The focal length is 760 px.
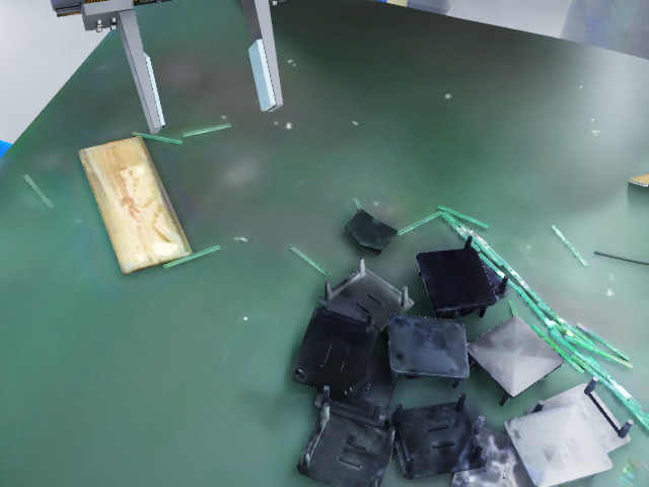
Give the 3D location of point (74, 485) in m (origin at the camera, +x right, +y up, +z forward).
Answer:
(-0.128, -0.124, 0.390)

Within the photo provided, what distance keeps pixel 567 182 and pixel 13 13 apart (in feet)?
5.745

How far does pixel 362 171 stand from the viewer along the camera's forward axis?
0.550 meters

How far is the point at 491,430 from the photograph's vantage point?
0.416m

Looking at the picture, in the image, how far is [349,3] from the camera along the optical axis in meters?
0.695

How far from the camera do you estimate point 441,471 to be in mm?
397

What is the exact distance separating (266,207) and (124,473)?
0.203m

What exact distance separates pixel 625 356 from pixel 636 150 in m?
0.195

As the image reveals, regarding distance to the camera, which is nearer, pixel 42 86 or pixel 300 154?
pixel 300 154

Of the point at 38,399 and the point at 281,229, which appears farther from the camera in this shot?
the point at 281,229

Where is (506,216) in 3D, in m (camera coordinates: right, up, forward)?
(0.126, 0.019, 0.527)

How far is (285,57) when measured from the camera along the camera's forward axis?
0.637m

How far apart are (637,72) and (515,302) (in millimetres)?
284

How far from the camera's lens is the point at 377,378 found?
1.422 ft

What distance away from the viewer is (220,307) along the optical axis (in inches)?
18.36

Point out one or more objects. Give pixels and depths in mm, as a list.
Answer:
- light brown strip [145,244]: 494 mm
- black square slab [462,278]: 462 mm
- slotted square slab [328,460]: 401 mm

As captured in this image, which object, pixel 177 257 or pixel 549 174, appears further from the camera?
pixel 549 174

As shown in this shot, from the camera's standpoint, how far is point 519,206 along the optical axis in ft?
1.751
